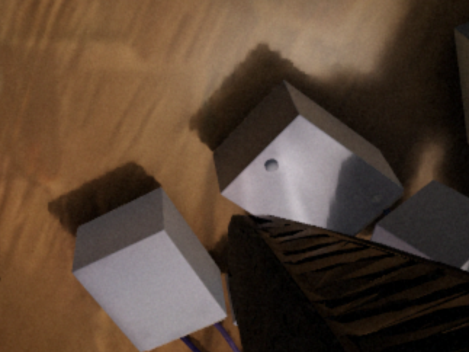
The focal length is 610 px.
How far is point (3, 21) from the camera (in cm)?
13.1
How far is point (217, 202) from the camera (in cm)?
15.3
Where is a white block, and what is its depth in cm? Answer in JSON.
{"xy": [128, 281], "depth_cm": 14.3}
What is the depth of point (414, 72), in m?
0.14
